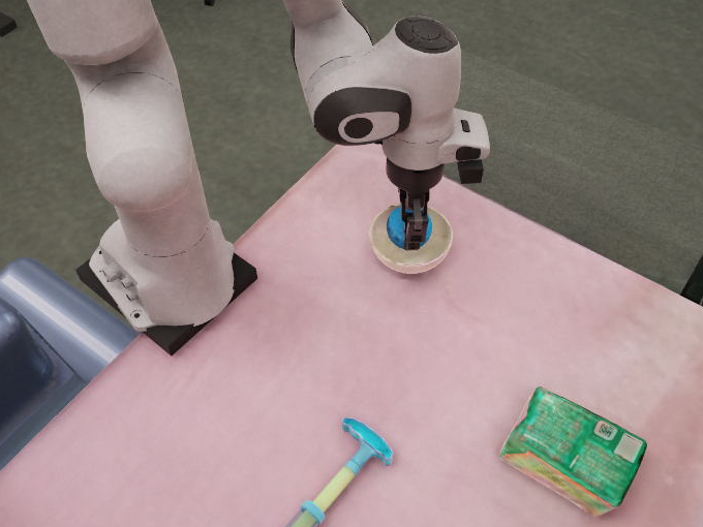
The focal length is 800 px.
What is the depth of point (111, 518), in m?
0.957
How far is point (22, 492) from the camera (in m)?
0.984
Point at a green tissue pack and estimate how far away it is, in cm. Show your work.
Position in the image: (552, 451)
Edge pixels: (553, 490), (595, 413)
Span in pixels = √((595 − 553)² + (490 − 413)²) = 88 px
Real span ≈ 10.4 cm
Depth = focal length × real span ÷ span in pixels = 800 × 10.4 ÷ 88 = 94.5 cm
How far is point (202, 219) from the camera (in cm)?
100.1
